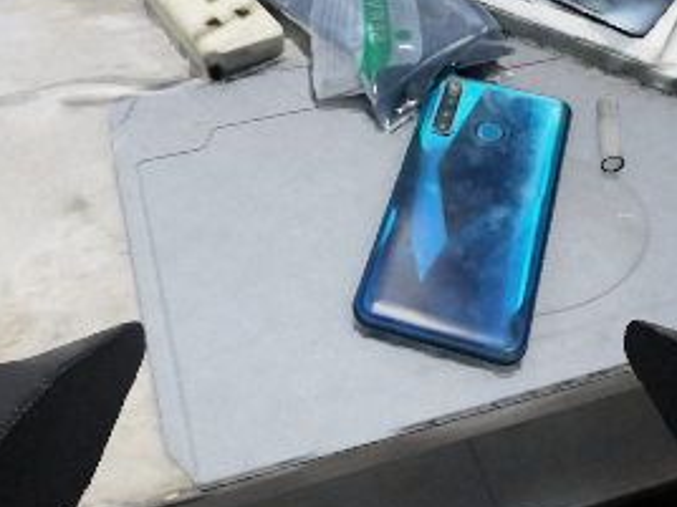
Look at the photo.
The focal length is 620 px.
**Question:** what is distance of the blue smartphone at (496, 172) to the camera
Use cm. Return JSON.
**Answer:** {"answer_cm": 30.1}

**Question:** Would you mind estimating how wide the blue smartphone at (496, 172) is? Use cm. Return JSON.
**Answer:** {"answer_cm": 7.5}

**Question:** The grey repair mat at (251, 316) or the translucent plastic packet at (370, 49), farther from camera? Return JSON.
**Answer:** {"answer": "translucent plastic packet"}

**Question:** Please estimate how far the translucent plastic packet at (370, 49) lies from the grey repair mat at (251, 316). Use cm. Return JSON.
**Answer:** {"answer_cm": 16.0}

